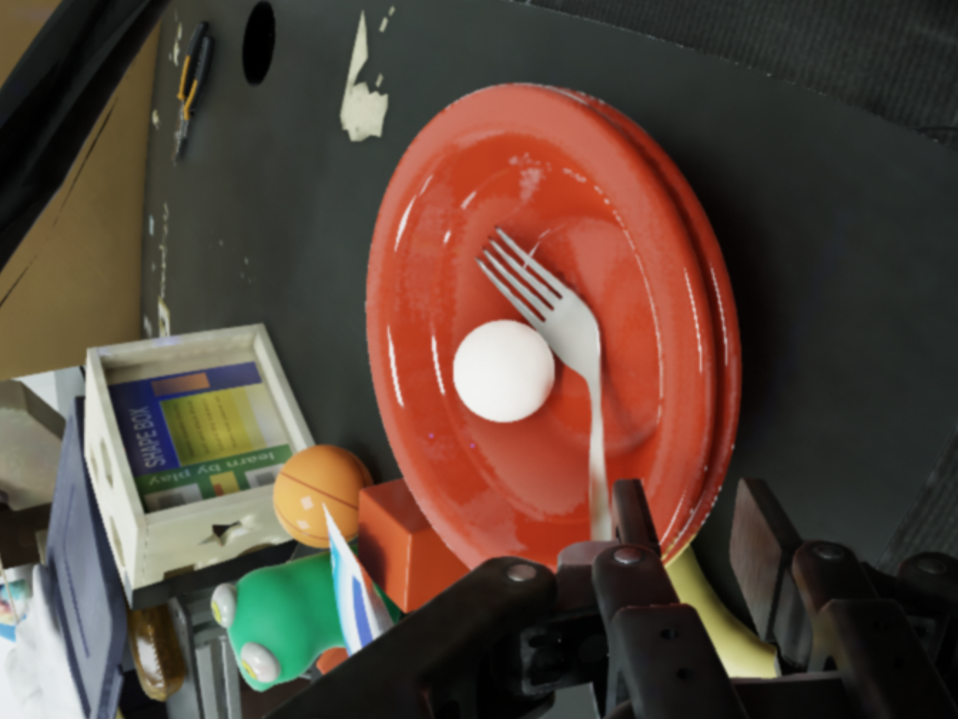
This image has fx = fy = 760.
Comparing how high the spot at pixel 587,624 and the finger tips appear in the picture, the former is lower.
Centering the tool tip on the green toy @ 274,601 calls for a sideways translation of 7.3 in to the left.
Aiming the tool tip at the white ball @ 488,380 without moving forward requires 2.1 in to the left and 0.2 in up.
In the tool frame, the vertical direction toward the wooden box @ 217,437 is down.
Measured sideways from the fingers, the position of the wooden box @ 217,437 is 10.3 in to the left.
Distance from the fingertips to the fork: 4.7 in.
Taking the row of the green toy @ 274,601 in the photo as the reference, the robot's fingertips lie above it.
